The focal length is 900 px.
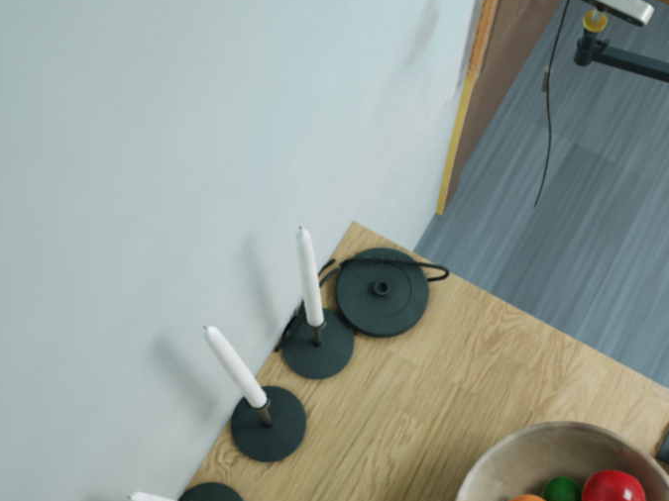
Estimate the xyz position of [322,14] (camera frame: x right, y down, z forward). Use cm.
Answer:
(-1.1, -22.4, 84.9)

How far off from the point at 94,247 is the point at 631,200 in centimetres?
192.3

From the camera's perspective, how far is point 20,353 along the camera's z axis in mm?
644

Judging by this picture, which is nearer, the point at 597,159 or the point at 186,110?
the point at 186,110

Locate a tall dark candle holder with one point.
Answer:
(282,421)

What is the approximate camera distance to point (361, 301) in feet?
4.504

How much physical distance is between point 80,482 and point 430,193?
1327 millimetres

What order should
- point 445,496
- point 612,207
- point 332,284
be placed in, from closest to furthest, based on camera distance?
point 445,496 → point 332,284 → point 612,207

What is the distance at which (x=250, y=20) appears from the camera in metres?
0.710

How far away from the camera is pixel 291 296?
4.321 ft

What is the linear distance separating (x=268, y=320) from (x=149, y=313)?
17.12 inches

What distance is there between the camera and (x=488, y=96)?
2132 mm

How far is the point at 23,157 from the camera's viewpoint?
1.725ft

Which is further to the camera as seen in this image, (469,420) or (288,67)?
(469,420)

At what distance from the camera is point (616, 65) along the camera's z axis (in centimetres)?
112.1

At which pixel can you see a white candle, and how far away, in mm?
(303, 258), 983 mm

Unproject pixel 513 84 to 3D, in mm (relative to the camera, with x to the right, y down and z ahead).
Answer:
(495, -459, 2457)

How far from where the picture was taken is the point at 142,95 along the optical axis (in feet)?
2.016

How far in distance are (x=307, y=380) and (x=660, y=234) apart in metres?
1.312

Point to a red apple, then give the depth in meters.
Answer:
(607, 492), 1.162 meters
